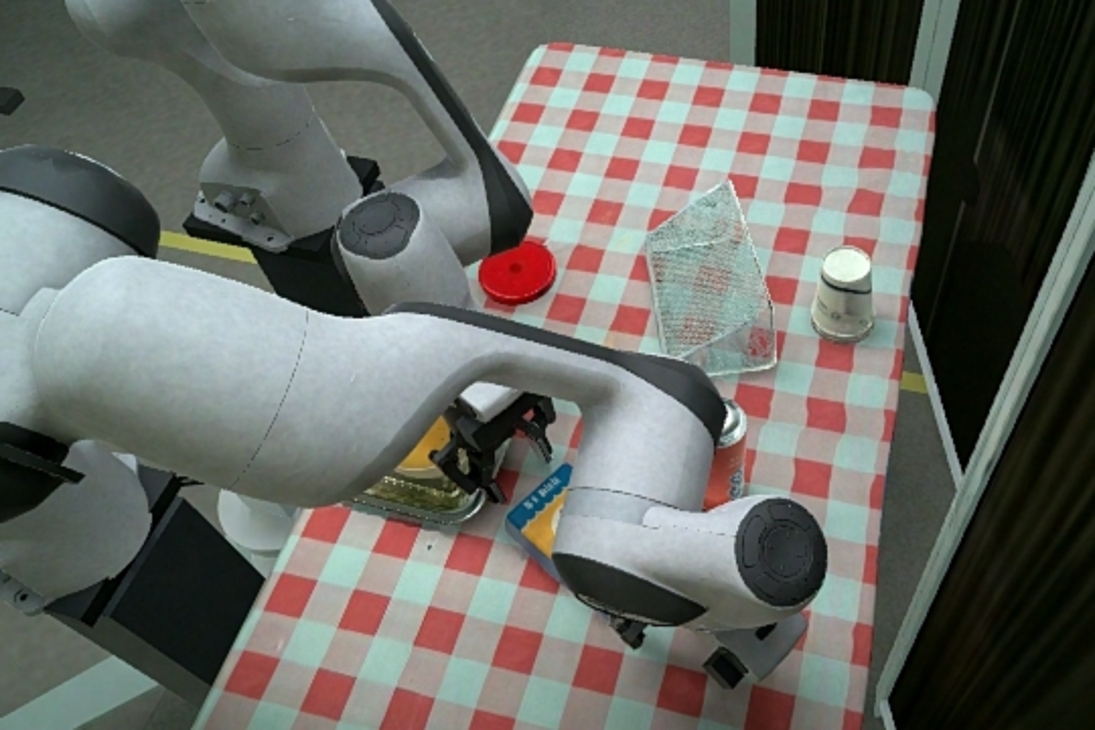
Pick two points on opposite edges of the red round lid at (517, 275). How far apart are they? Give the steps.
Real size ≈ 9.7 cm
Endpoints: (482, 291), (554, 259)
Size in pixels = √((554 - 482)² + (291 - 259)²) = 79 px
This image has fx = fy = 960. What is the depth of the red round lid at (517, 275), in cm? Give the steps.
Depth = focal length × real size / size in pixels = 960 × 9.7 / 79 = 117.9 cm
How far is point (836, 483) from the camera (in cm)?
100.7
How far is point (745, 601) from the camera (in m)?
0.61
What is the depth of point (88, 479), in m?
0.94
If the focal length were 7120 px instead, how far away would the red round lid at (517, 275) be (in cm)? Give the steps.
Depth = focal length × real size / size in pixels = 7120 × 9.7 / 79 = 874.2 cm
